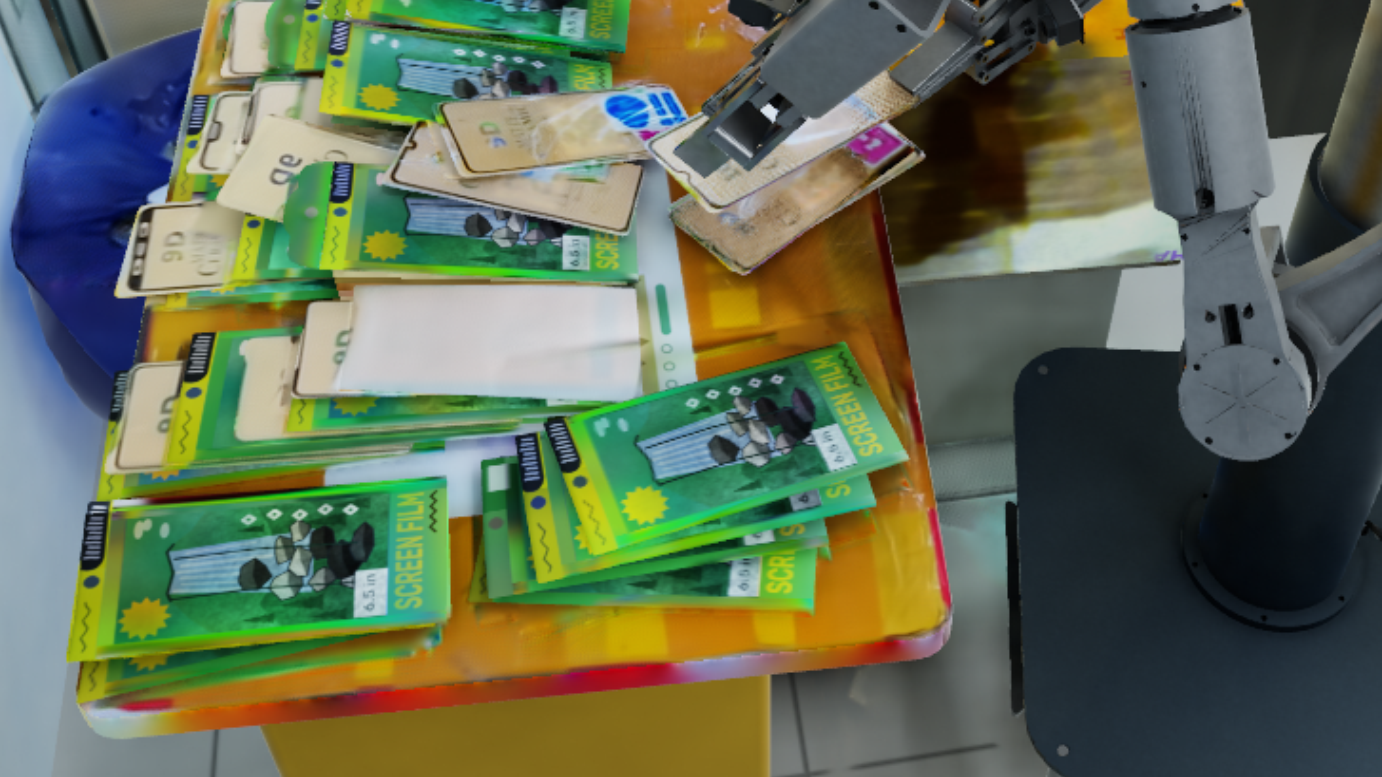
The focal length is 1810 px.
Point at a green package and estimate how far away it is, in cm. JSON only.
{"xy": [711, 449], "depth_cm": 102.2}
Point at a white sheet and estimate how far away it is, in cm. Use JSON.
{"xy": [487, 329], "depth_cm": 108.3}
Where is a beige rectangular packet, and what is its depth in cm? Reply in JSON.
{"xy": [538, 130], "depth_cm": 119.2}
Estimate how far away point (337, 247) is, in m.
1.090
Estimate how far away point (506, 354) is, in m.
1.072
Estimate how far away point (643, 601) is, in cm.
98.0
